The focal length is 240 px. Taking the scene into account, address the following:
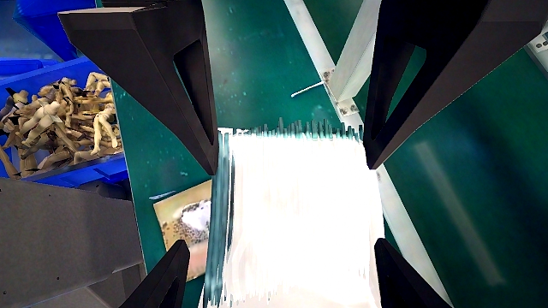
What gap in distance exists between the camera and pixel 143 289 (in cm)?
8.4

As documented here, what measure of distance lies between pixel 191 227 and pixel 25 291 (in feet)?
0.73

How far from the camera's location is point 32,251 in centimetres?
35.0

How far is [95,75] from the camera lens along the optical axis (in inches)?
34.12

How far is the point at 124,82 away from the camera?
0.07 meters

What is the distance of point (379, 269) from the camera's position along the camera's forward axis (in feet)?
0.35

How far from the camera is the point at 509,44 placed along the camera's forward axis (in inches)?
2.54

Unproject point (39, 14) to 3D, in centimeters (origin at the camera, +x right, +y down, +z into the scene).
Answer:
(-85.8, -51.3, 87.5)

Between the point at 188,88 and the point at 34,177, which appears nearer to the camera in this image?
the point at 188,88

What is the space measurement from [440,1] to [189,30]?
87mm

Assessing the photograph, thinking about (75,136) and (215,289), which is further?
(75,136)

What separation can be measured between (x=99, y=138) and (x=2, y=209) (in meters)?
0.48

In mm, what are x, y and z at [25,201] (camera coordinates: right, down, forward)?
(-379, 72, 364)

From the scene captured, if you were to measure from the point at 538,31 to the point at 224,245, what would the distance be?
0.13 m

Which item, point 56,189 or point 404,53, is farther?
point 56,189

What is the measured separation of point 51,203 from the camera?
0.41 metres

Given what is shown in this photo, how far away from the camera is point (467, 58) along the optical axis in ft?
0.22
